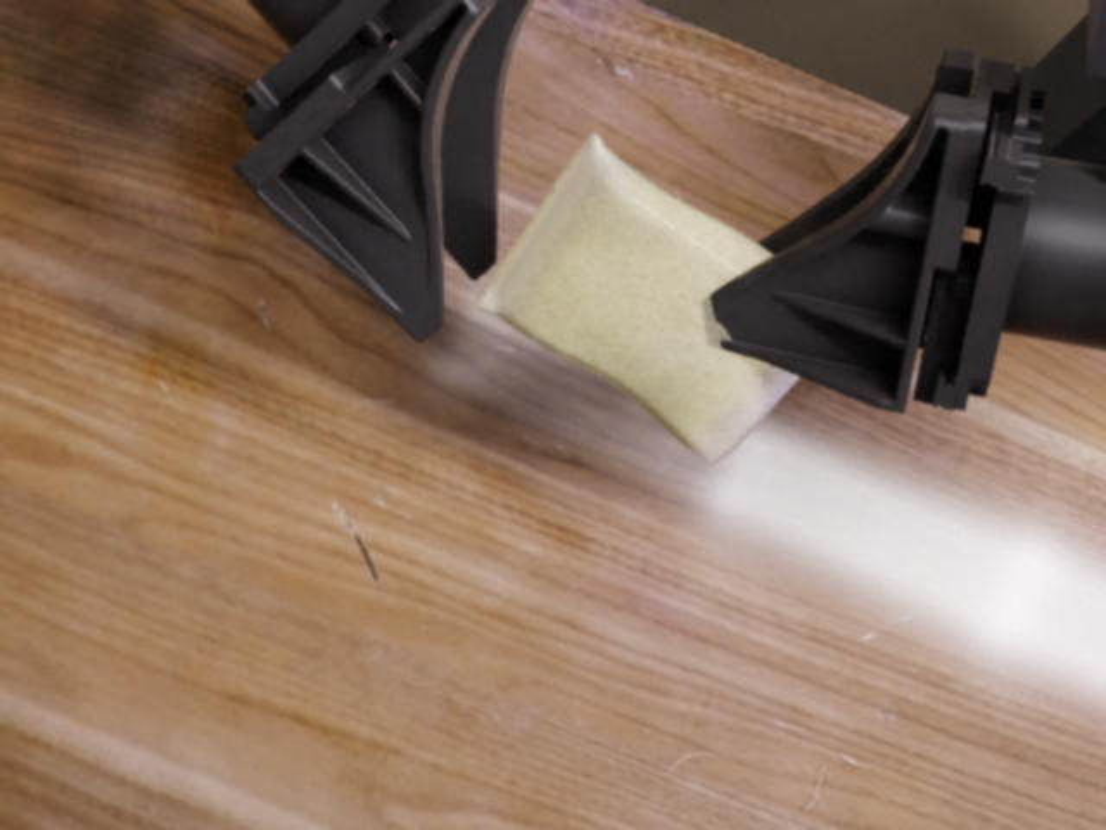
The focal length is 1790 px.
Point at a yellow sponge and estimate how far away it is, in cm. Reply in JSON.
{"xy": [616, 289], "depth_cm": 60.2}
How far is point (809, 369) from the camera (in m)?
0.587
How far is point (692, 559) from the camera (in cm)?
77.8
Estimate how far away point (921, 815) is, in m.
0.769
